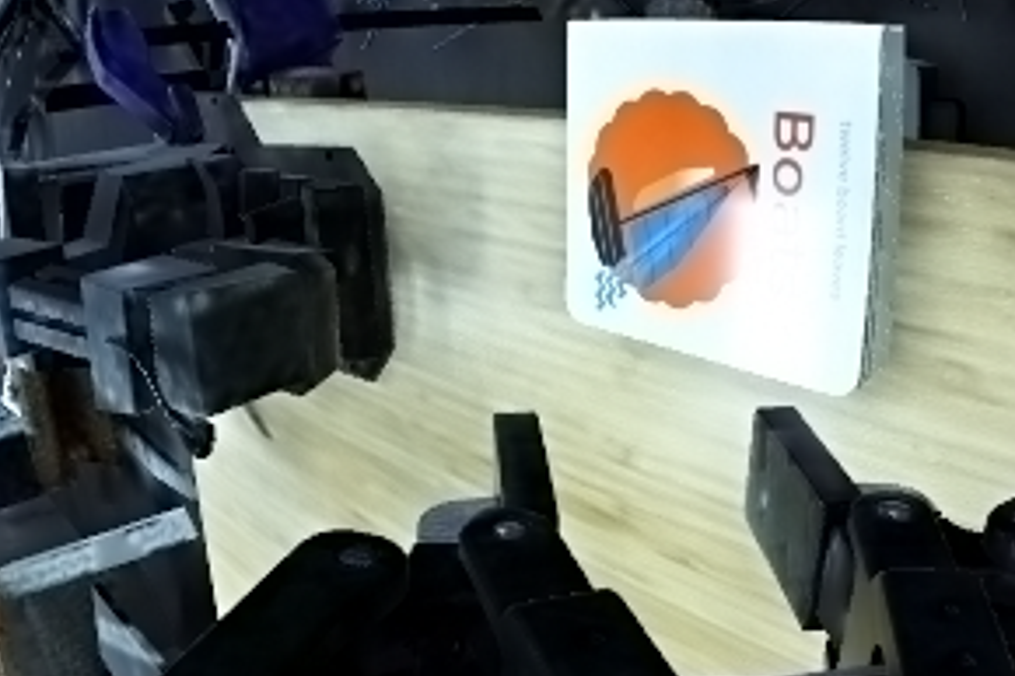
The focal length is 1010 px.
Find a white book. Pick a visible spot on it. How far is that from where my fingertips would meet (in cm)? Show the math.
Where the fingertips would meet: pixel (643, 458), depth ≈ 16.8 cm
White book: pixel (726, 222), depth ≈ 25.0 cm
Ahead = object depth − fingertip depth = 25.0 − 16.8 = 8.2 cm
Right of the fingertips ≈ 3.9 cm
Down from the fingertips ≈ -4.5 cm
Straight-line distance = √(ahead² + right² + down²) = √(8.2² + 3.9² + (-4.5)²) = 10.1 cm
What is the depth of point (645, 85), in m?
0.264
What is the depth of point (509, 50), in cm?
142.2
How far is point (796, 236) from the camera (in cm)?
23.4
